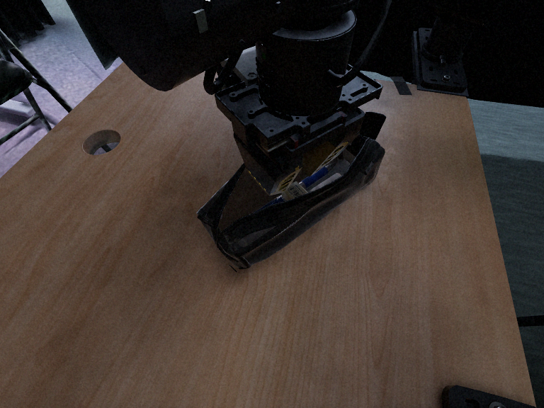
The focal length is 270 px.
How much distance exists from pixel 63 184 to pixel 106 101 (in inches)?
6.57

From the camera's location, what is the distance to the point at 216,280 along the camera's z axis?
10.63 inches

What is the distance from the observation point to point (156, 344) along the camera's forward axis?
24.0 centimetres

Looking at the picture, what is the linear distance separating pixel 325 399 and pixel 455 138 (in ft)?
1.209

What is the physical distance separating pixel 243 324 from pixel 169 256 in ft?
0.345

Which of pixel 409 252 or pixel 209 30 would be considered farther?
pixel 409 252

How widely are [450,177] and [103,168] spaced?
447 mm

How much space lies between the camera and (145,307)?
25.8 cm

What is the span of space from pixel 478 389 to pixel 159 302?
11.21 inches

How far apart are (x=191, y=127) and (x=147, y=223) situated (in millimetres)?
162

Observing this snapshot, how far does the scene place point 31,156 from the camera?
1.215ft

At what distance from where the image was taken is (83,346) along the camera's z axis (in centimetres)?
24.1

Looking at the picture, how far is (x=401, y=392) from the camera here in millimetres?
215

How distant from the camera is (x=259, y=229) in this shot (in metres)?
0.226

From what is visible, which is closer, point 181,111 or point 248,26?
point 248,26

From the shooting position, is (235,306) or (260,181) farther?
(235,306)

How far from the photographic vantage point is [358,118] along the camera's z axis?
19.3 centimetres

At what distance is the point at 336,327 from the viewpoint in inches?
9.58

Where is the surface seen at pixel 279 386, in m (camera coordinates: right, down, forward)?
(0.007, 0.150, 0.220)

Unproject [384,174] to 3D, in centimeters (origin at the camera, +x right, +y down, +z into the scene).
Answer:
(14.6, -3.8, 34.2)

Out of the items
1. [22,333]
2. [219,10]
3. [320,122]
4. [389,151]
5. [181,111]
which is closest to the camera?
[219,10]

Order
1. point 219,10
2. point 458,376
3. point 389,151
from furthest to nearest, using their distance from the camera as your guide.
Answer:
point 389,151, point 458,376, point 219,10

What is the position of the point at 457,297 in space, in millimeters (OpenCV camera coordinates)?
(179, 91, 255)
